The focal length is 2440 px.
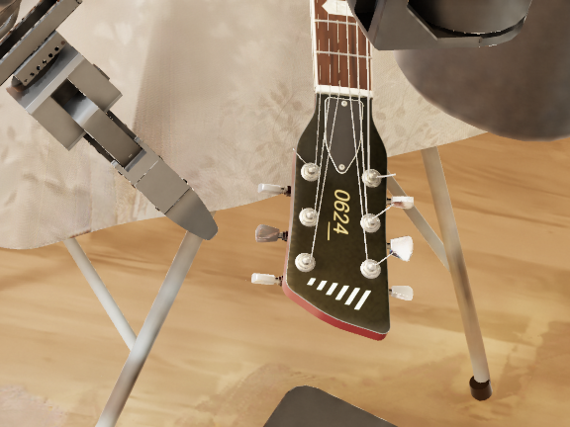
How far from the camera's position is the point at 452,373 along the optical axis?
287.4 cm

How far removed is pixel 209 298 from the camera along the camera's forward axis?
2.884 m

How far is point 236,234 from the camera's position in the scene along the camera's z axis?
9.733 ft

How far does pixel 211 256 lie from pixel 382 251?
3.893 feet

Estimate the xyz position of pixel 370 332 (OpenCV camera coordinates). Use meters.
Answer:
(0.061, 0.085, 1.737)

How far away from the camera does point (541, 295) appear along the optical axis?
9.826 feet

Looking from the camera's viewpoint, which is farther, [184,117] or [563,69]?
[184,117]

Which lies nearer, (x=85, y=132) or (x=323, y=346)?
(x=85, y=132)

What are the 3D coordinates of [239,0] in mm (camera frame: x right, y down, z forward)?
(-40, -188, 2152)

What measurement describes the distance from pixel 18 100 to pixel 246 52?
558 millimetres

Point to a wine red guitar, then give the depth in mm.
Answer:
(348, 283), 1744 mm

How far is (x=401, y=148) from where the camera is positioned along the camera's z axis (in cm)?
241.2

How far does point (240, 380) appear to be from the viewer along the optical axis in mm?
2802

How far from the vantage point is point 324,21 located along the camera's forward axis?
72.44 inches

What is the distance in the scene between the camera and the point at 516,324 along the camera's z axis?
295.1cm

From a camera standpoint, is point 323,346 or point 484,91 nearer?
point 484,91

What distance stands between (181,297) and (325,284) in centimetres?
114.7

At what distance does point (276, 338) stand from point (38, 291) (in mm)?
284
